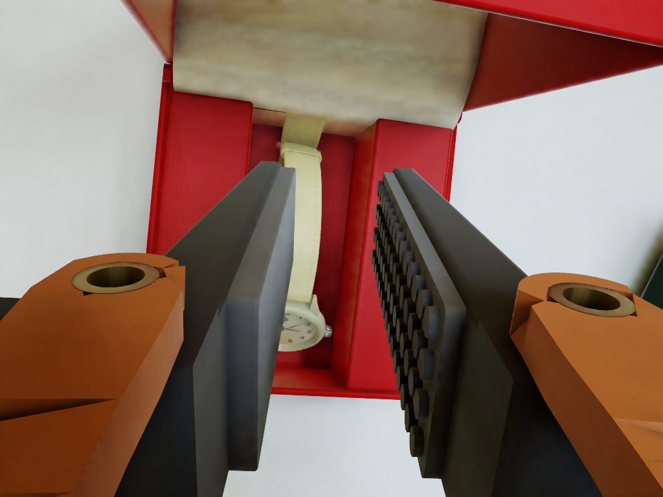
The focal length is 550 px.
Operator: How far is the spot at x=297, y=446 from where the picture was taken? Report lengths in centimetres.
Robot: 23
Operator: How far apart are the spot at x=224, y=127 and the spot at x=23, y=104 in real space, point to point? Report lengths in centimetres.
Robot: 9
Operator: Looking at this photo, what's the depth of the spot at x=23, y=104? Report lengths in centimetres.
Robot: 21
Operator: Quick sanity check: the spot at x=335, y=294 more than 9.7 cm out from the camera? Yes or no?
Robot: yes
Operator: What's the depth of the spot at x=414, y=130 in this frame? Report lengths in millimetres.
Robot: 192
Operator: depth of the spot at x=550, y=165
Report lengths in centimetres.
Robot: 25
